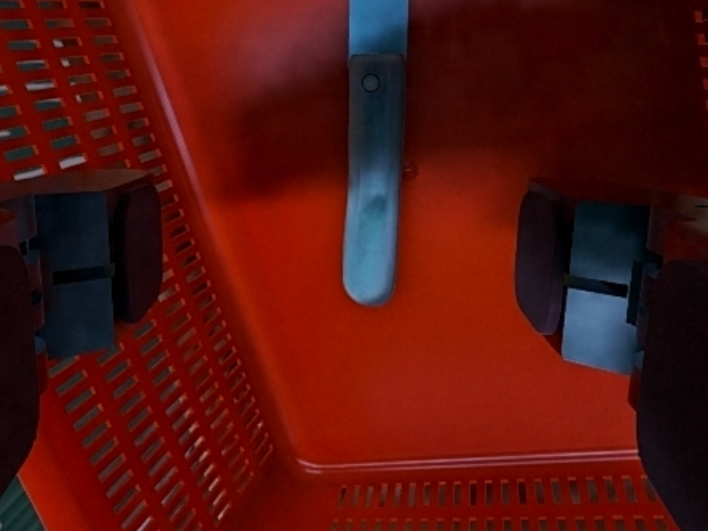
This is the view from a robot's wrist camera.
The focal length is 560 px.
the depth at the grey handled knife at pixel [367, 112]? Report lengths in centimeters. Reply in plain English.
Around 20.3 centimeters.
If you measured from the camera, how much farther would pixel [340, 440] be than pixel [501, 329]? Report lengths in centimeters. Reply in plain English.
4.4 centimeters behind.
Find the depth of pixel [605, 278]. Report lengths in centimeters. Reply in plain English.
It's about 11.0 centimeters away.
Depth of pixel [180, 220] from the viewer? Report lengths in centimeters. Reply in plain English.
Maybe 23.8 centimeters.
